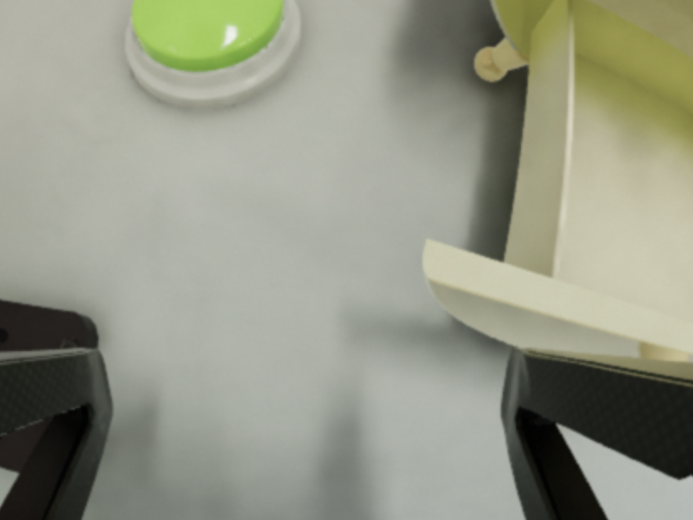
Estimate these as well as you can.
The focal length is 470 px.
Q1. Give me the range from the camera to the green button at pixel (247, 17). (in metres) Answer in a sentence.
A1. The estimated depth of the green button at pixel (247, 17) from the camera is 0.172 metres.

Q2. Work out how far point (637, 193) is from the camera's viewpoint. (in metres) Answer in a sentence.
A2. From the lens, point (637, 193) is about 0.175 metres away.

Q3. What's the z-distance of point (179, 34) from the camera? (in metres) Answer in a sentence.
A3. In camera coordinates, point (179, 34) has a depth of 0.166 metres.

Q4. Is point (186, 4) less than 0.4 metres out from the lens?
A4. yes

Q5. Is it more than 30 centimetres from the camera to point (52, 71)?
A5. no

